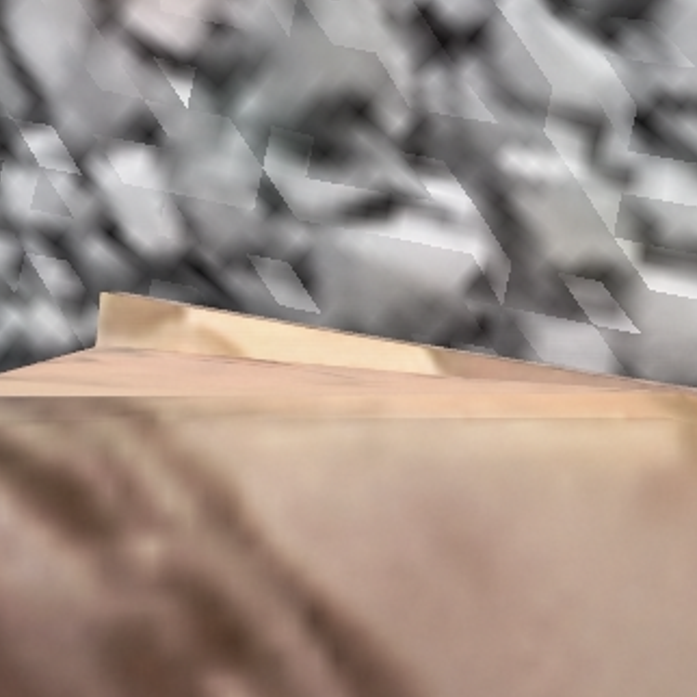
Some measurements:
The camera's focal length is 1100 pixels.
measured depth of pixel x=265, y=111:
17.4 centimetres
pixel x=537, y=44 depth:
17.1 centimetres
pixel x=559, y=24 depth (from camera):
17.2 centimetres
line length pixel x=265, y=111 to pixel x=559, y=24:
4.8 centimetres
